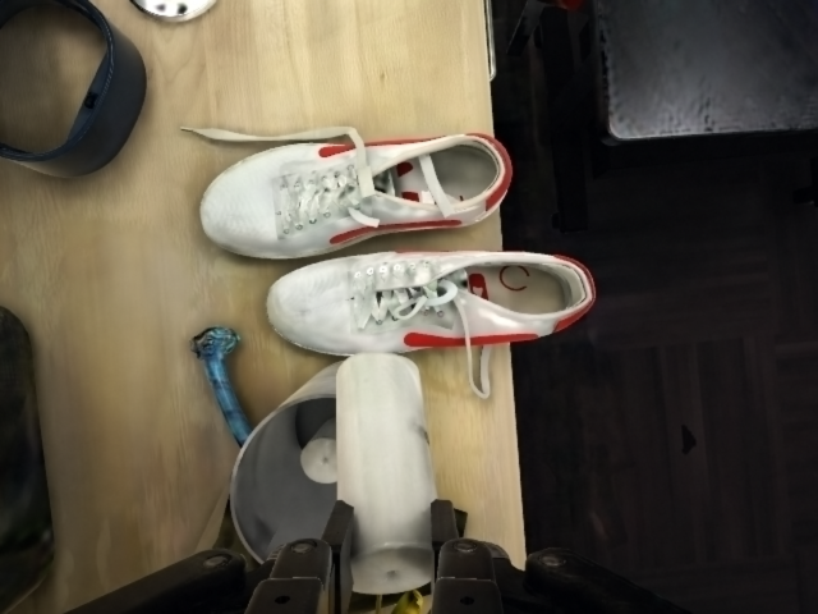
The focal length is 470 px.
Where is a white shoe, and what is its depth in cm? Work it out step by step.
Location: (306, 181)
Opposite edges: (200, 214), (512, 170)
Span in the image = √((512 - 200)² + (214 - 170)²) = 315 px
Real span ≈ 22.9 cm
Distance = focal length · real span / span in the image = 470 · 22.9 / 315 = 34.2 cm
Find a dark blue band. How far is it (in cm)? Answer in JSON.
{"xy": [91, 147], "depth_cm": 35.6}
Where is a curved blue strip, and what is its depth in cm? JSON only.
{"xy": [208, 348], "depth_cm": 36.7}
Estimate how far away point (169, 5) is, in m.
0.38
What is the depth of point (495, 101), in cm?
124.7
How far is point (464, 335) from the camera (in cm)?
34.2
